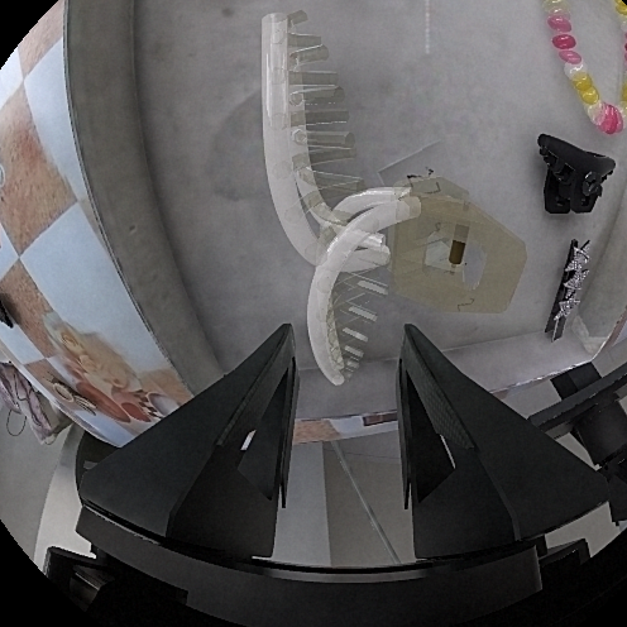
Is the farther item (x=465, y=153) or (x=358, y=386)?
(x=358, y=386)

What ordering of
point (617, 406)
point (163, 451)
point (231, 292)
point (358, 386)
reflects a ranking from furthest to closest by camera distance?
point (617, 406) → point (358, 386) → point (231, 292) → point (163, 451)

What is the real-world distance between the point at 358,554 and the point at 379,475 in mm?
591

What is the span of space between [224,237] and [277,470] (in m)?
0.076

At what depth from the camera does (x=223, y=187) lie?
0.241 ft

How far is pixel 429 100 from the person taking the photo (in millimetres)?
57

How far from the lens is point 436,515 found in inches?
2.04

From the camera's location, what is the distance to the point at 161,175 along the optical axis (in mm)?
69

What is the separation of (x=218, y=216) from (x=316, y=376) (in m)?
0.081

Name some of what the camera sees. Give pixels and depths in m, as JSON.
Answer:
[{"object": "pink yellow beaded bracelet", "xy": [598, 113], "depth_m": 0.040}, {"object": "silver star hair clip", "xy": [564, 298], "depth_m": 0.101}]

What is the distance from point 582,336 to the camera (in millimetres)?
113

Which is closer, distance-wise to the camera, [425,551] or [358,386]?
[425,551]

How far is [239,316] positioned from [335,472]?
1740mm

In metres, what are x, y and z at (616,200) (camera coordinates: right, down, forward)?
(0.146, -0.052, 0.069)

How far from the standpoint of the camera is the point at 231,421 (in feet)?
0.163

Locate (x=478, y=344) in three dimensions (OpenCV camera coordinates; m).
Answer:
(0.085, 0.017, 0.128)

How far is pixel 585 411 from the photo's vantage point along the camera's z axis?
0.179 metres

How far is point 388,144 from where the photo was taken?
0.067 m
